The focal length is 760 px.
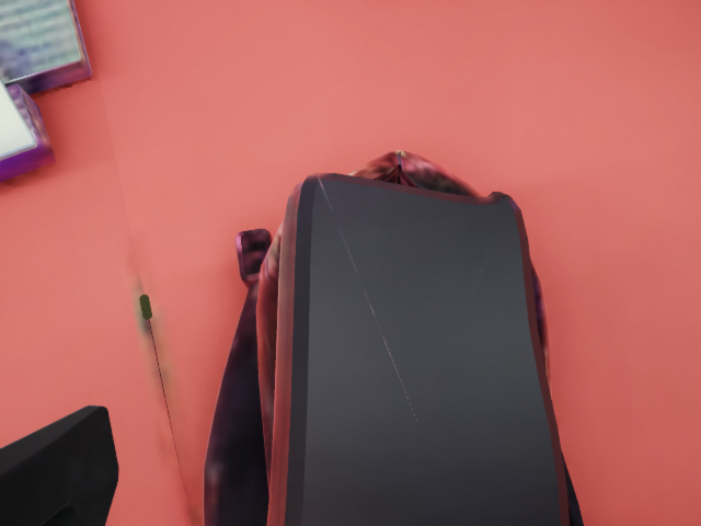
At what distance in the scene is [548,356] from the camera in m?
0.135

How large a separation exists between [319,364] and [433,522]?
2.7 centimetres

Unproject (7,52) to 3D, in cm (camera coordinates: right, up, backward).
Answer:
(-8.4, 5.2, -18.7)

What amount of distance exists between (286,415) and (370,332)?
0.017 metres

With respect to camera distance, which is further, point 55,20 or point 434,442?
point 55,20

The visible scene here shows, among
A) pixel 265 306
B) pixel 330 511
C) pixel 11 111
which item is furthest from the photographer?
pixel 11 111

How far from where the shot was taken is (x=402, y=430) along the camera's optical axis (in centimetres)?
10.9

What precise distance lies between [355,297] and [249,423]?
0.050 metres

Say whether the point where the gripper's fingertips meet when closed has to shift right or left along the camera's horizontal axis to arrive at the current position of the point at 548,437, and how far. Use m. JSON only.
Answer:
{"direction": "right", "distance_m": 0.021}

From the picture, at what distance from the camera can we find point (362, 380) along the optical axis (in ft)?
0.361

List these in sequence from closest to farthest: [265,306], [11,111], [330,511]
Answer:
[330,511]
[265,306]
[11,111]

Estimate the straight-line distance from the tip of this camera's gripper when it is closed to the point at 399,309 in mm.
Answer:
22

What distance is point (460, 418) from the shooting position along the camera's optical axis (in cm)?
11.1

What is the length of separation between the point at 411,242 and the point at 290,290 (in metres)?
0.020

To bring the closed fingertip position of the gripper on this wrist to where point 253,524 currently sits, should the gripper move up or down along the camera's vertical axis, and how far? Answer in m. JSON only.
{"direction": "down", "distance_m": 0.021}

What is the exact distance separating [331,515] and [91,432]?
0.117 ft

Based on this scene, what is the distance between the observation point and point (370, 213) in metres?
0.118

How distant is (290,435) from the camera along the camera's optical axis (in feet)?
0.355

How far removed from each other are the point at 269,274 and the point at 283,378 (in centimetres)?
2.9

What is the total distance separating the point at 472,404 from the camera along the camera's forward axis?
0.111 m

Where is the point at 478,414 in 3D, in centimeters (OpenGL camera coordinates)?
(1.9, -2.2, -11.1)

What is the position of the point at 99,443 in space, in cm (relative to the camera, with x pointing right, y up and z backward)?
(-3.6, -2.6, -11.1)

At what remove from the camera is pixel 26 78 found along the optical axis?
186 millimetres

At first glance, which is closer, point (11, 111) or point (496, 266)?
point (496, 266)

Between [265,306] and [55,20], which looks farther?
[55,20]

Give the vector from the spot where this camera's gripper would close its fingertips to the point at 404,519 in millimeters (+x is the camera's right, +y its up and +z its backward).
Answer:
(0, -7, 8)

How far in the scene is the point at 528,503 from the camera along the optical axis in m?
0.108
